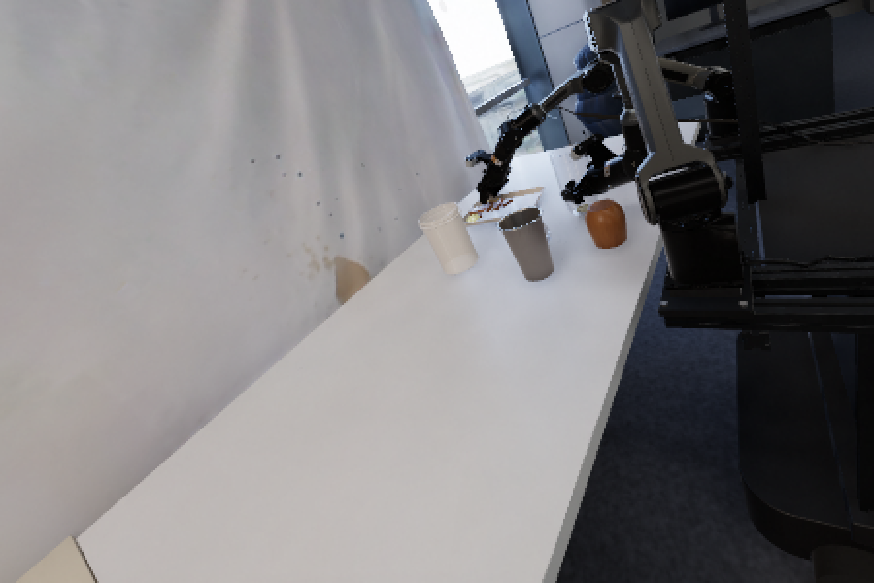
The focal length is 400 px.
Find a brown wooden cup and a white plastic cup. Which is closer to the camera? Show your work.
Brown wooden cup: at (612, 232), depth ≈ 76.4 cm
White plastic cup: at (439, 224), depth ≈ 87.1 cm
Depths: 76.4 < 87.1
Answer: brown wooden cup
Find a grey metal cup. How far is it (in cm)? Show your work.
Pixel: (521, 222)
Opposite edges: (517, 210), (533, 281)
Size in the image = √((533 - 517)² + (281 - 210)²) = 73 px
Actual size ≈ 14.3 cm
Depth = focal length × actual size / size in the image = 400 × 14.3 / 73 = 78.4 cm
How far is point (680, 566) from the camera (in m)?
0.91
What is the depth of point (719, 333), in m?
1.43
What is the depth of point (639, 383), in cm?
136.9
